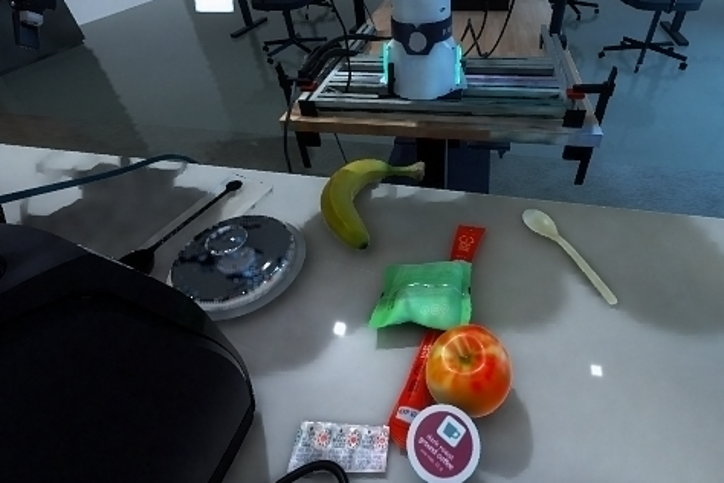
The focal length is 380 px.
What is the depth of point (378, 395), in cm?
33.3
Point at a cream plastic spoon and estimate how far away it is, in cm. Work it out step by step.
Location: (543, 222)
Endpoints: (526, 209), (617, 300)
Size in pixels = sqrt((617 - 526)^2 + (300 - 209)^2) = 129 px
Real size ≈ 14.9 cm
Depth = focal length * real size / size in pixels = 380 * 14.9 / 129 = 43.9 cm
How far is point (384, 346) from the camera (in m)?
0.37
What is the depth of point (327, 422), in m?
0.32
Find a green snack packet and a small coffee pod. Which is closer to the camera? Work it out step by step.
Green snack packet: pixel (448, 303), depth ≈ 36.3 cm
Small coffee pod: pixel (452, 457), depth ≈ 25.6 cm
Comparison: 25.6 < 36.3
Closer to the camera: small coffee pod
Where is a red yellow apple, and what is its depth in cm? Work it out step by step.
Location: (454, 359)
Endpoints: (429, 351), (510, 386)
Size in pixels = sqrt((510 - 429)^2 + (386 - 351)^2) = 88 px
Real size ≈ 6.6 cm
Depth = focal length * real size / size in pixels = 380 * 6.6 / 88 = 28.5 cm
